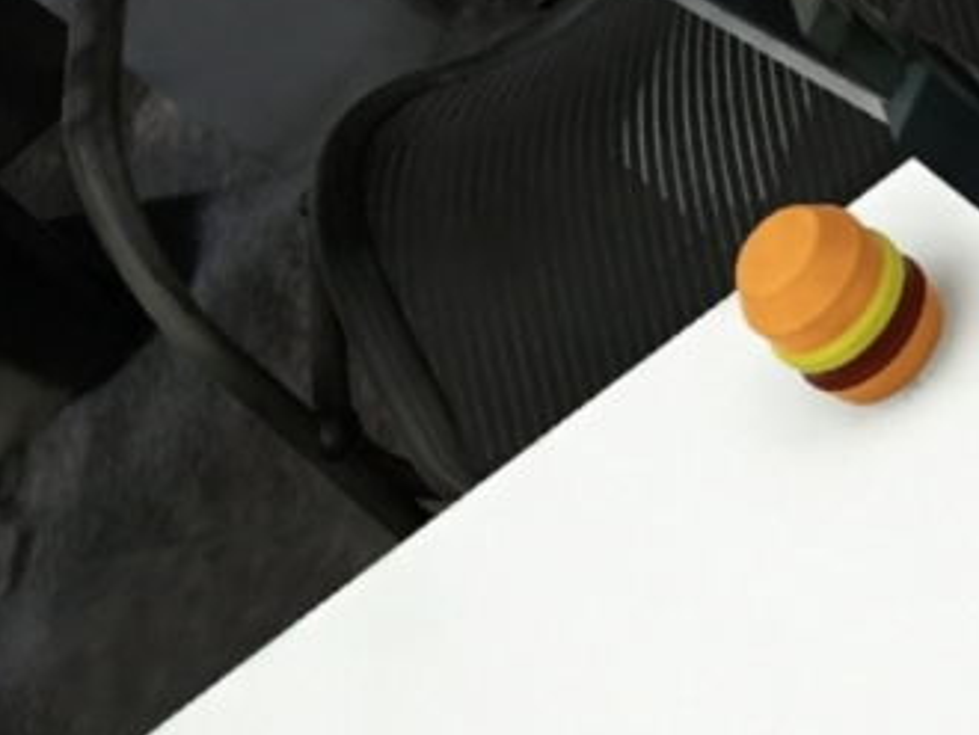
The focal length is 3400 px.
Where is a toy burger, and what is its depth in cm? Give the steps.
Position in the image: (826, 291)
Endpoints: (756, 229), (918, 373)
Apparent size = √((918 - 756)² + (373 - 229)²) = 217 px
Actual size ≈ 7.1 cm
Distance from the camera = focal length × actual size / apparent size = 3400 × 7.1 / 217 = 111.2 cm
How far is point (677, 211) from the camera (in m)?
1.902
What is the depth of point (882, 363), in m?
1.105
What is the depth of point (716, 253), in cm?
187.4
